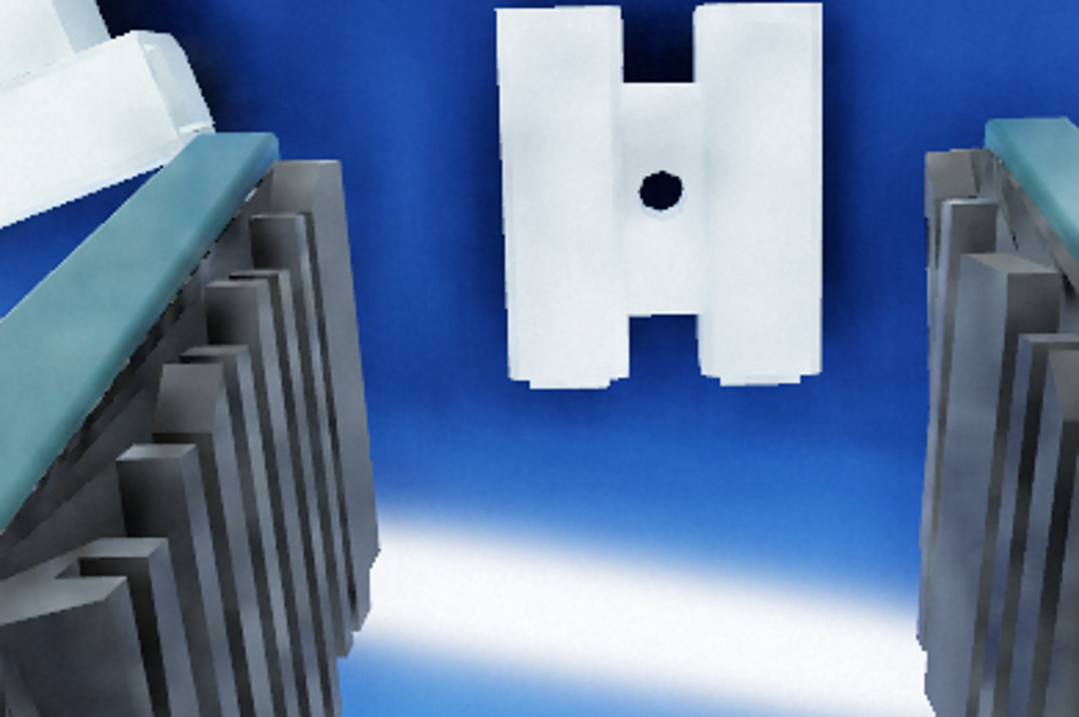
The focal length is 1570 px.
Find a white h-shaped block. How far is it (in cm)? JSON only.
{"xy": [724, 158], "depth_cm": 8.5}
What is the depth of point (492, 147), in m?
0.093
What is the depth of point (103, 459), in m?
0.049
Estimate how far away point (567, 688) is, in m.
0.100
